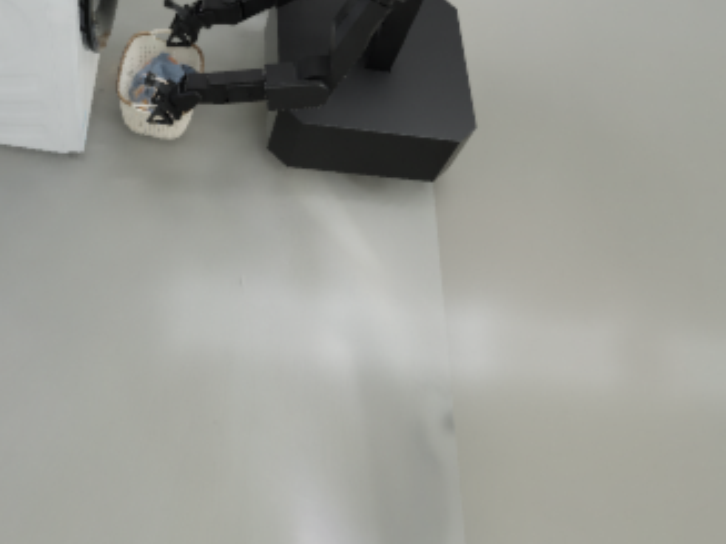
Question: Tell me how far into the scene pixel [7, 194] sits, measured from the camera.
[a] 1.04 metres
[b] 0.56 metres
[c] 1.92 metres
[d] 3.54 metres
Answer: [c] 1.92 metres

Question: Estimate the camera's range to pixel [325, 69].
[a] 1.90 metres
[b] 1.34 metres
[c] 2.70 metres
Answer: [a] 1.90 metres

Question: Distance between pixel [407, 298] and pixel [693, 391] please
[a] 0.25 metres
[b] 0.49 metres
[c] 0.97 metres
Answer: [c] 0.97 metres

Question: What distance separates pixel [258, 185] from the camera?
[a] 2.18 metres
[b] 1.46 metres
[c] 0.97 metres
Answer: [a] 2.18 metres

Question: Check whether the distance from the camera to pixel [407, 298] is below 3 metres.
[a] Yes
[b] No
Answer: [a] Yes

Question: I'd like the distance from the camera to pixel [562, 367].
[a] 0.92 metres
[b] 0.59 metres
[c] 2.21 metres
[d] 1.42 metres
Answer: [c] 2.21 metres

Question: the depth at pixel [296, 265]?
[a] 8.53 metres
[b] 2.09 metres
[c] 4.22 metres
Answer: [b] 2.09 metres

